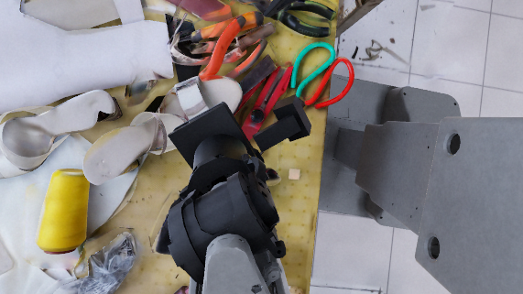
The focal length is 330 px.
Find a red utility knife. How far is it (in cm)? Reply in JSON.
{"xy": [262, 111], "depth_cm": 58.8}
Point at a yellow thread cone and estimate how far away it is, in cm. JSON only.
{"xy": [67, 215], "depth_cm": 52.1}
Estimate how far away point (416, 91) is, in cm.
113.1
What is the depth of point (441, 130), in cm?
40.4
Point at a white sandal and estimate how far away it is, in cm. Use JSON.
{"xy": [119, 161], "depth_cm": 51.7}
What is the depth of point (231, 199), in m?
0.227
